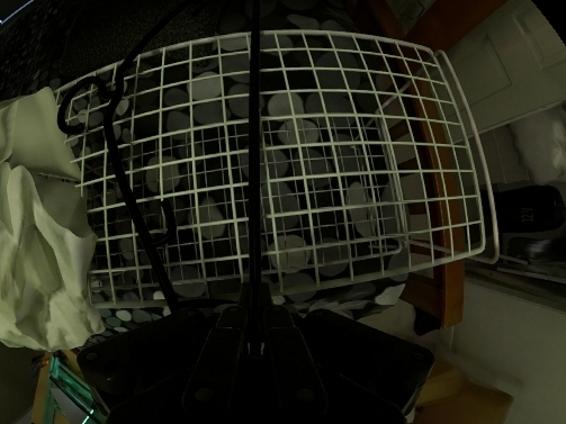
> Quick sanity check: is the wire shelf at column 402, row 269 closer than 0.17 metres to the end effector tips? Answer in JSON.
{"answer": true}
